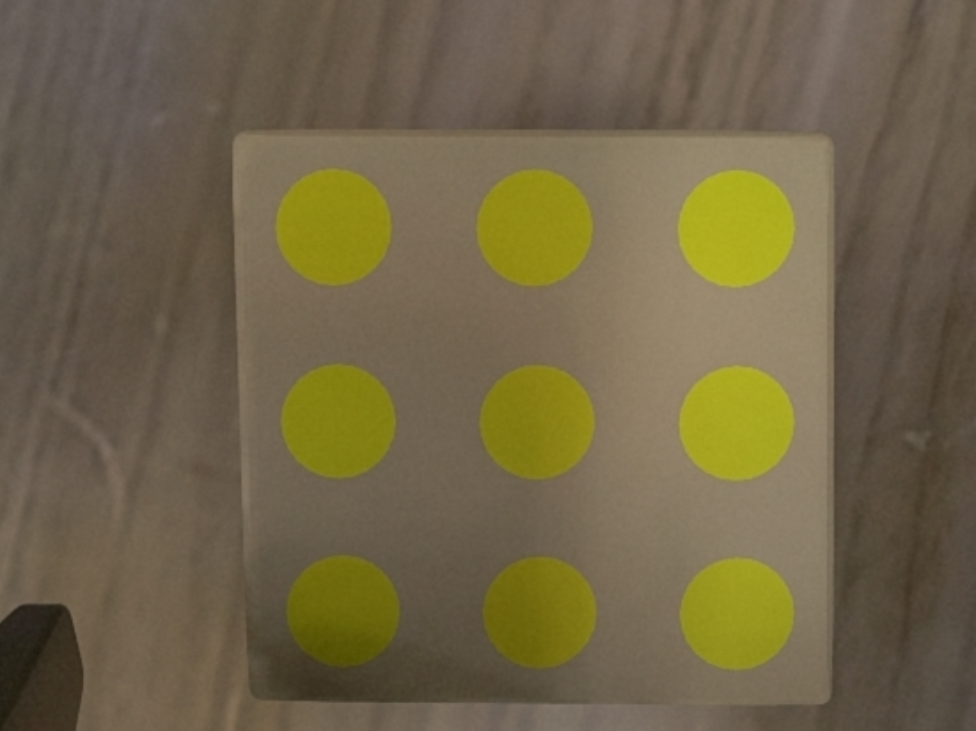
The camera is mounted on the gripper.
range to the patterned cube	10.5 centimeters
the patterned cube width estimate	5.7 centimeters
